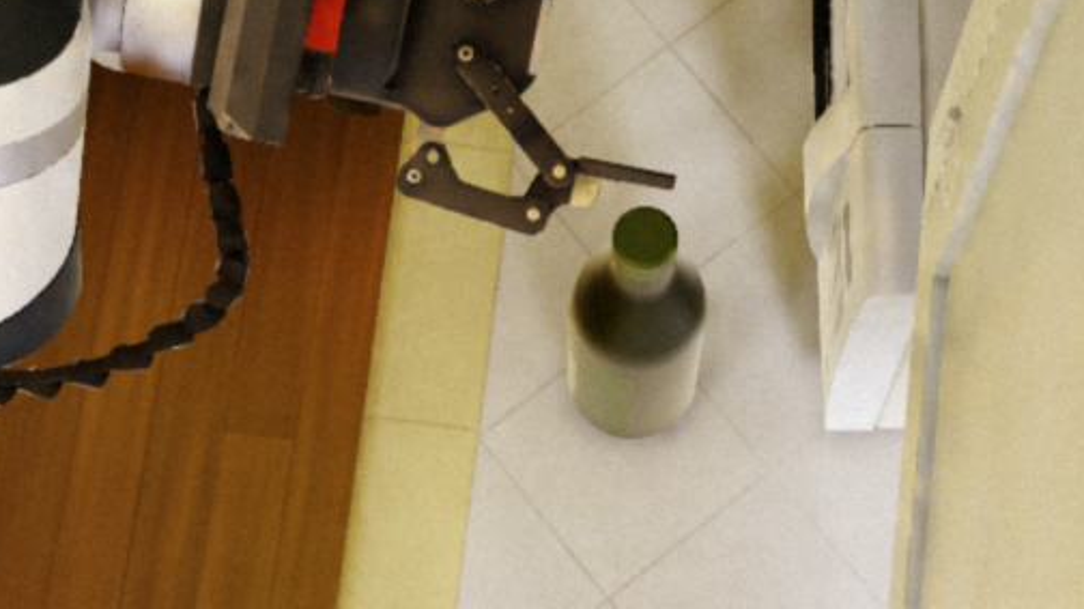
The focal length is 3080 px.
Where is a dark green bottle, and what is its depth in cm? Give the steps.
Position in the image: (667, 315)
Endpoints: (567, 332), (700, 349)
Apparent size = sqrt((700 - 567)^2 + (349 - 332)^2) = 134 px
True size ≈ 6.5 cm
Distance = focal length * true size / apparent size = 3080 * 6.5 / 134 = 149.4 cm
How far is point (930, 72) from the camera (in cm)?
140.4
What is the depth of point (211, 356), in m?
2.51
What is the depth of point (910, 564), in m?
1.18
